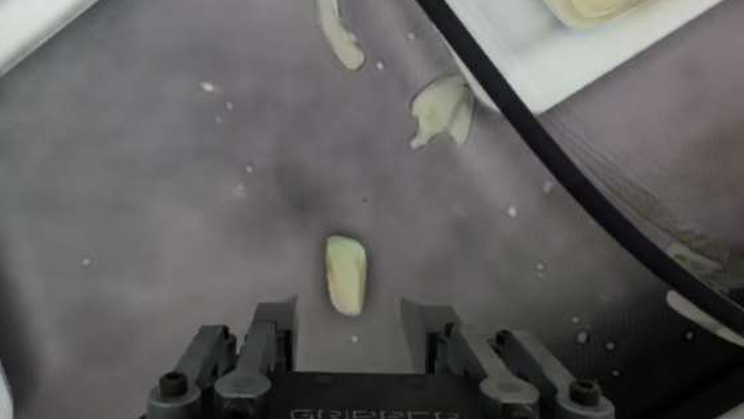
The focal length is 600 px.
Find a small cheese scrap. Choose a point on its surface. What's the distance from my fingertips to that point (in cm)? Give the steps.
Where the fingertips would meet: at (349, 299), depth: about 22.9 cm
Small cheese scrap: at (349, 251), depth: about 26.4 cm
Forward = object depth - fingertip depth = 26.4 - 22.9 = 3.5 cm
Right of the fingertips: about 0.2 cm
Down from the fingertips: about -1.2 cm
Total distance = sqrt(forward^2 + right^2 + down^2) = sqrt(3.5^2 + 0.2^2 + (-1.2)^2) = 3.7 cm
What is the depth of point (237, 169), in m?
0.262
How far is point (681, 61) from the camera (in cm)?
26.7
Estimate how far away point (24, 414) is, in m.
0.274
